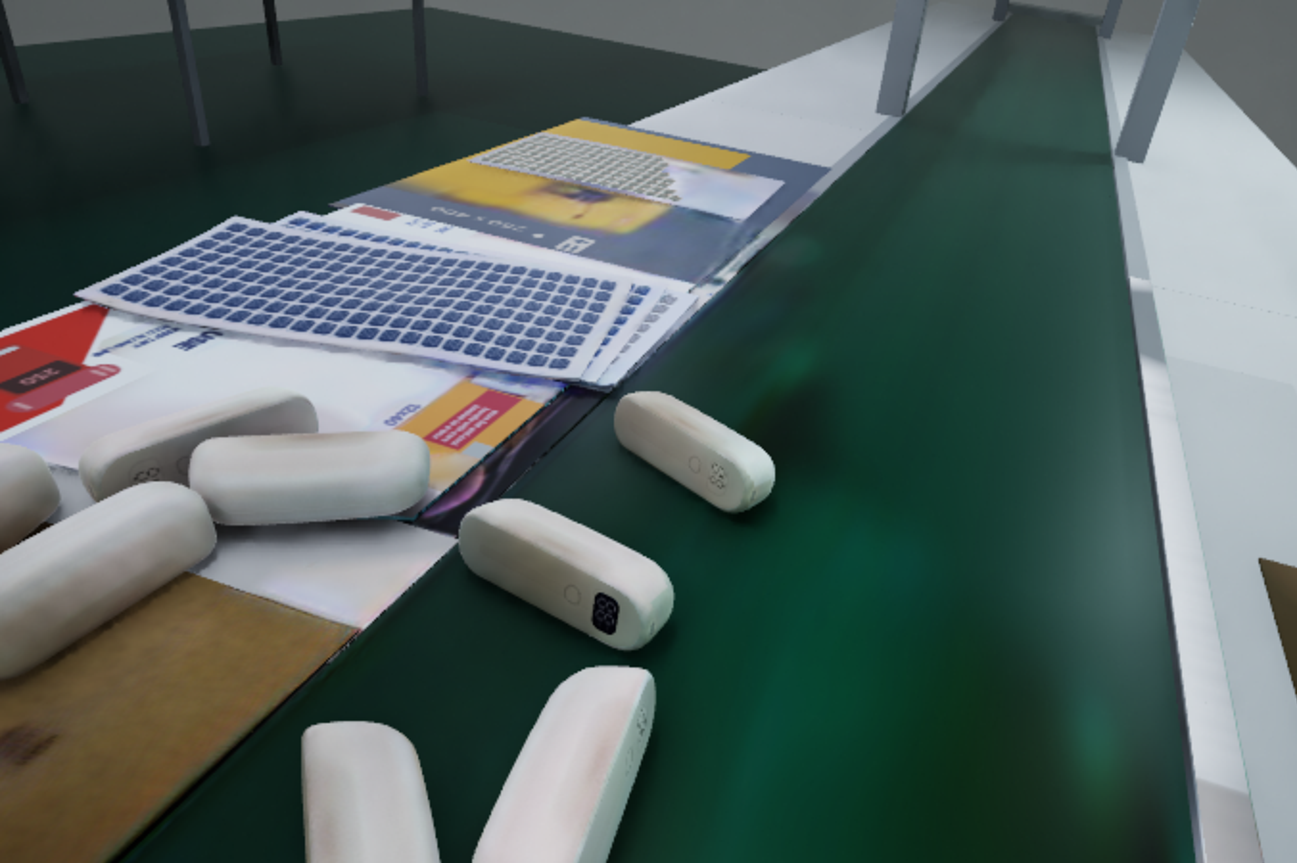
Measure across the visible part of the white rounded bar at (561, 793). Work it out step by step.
Physical span ≈ 4.4 cm
Edge pixels: (508, 775), (622, 815)
Apparent span = √((622 - 508)² + (815 - 775)²) = 121 px
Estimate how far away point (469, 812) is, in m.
0.329
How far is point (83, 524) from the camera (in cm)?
37.3
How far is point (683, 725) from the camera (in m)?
0.375
